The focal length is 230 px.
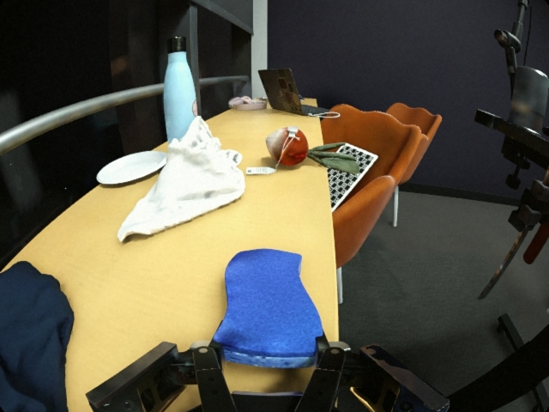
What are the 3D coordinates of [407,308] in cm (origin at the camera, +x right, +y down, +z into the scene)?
(64.5, 49.9, 93.8)

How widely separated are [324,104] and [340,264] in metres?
1.441

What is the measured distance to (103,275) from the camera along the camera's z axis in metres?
0.200

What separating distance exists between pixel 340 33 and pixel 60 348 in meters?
2.026

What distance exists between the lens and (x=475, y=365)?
23.31 inches

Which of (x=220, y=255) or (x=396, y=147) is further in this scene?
(x=396, y=147)

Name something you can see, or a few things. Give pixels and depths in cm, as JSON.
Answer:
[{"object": "white plate", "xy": [123, 166], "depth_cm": 47.1}, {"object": "blue sponge", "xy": [259, 337], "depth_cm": 12.2}, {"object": "pink headphones", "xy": [258, 106], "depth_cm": 106.6}, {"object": "black laptop", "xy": [280, 86], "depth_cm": 92.9}, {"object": "metal cylinder", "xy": [520, 114], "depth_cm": 16.1}, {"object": "white cloth", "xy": [204, 184], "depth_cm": 30.4}]

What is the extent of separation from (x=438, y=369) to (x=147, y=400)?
110.8 centimetres

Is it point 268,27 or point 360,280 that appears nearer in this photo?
point 360,280

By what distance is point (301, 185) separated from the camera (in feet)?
1.237

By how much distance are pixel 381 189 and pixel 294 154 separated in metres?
0.248

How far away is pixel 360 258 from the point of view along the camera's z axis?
4.122ft

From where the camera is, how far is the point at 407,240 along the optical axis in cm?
137.3

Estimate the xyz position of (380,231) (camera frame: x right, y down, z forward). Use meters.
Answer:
(0.717, 0.171, 1.469)

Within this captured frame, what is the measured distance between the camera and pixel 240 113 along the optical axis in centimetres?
100.5

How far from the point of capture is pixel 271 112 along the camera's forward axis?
1.012 meters

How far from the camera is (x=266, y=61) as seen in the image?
5.172 ft
